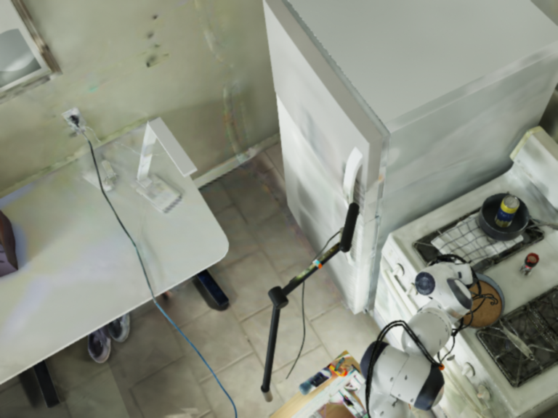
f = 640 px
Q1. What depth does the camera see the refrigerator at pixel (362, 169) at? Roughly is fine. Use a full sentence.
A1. The refrigerator at pixel (362, 169) appears at a camera distance of 7 feet.

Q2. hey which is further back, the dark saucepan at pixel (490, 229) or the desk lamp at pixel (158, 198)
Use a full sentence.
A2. For the dark saucepan at pixel (490, 229) versus the desk lamp at pixel (158, 198), the deeper object is the desk lamp.

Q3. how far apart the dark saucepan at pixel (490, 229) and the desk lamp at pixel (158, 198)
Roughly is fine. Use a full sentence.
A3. The real-world distance between the dark saucepan at pixel (490, 229) and the desk lamp at pixel (158, 198) is approximately 4 feet.

